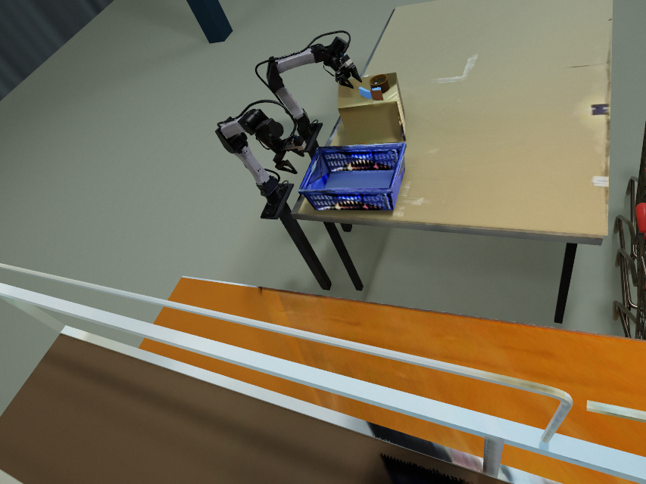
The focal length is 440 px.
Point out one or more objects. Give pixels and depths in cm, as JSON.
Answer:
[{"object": "blue plastic crate", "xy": [373, 179], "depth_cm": 201.0}]

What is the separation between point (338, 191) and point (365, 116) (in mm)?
455

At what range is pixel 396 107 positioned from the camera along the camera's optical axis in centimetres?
197.0

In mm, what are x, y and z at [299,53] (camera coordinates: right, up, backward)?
(-109, 876, -2016)

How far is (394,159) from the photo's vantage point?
1.960 metres

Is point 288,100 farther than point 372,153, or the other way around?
point 288,100

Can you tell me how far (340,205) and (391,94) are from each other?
0.559 m

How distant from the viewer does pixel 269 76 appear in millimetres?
2036

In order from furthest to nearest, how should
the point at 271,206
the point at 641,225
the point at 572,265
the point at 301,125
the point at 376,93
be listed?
the point at 301,125 > the point at 271,206 > the point at 376,93 > the point at 572,265 > the point at 641,225

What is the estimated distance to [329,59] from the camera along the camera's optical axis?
6.746 ft

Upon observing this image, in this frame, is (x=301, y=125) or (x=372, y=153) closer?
(x=372, y=153)

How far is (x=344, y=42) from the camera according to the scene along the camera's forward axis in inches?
79.65

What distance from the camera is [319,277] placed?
2.594m

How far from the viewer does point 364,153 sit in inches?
78.16

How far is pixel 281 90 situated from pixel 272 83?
63 millimetres

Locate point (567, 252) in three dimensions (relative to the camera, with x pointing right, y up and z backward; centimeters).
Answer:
(95.4, -3.9, -171.6)

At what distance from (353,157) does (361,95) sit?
301mm

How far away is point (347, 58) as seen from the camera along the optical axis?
195.2 centimetres
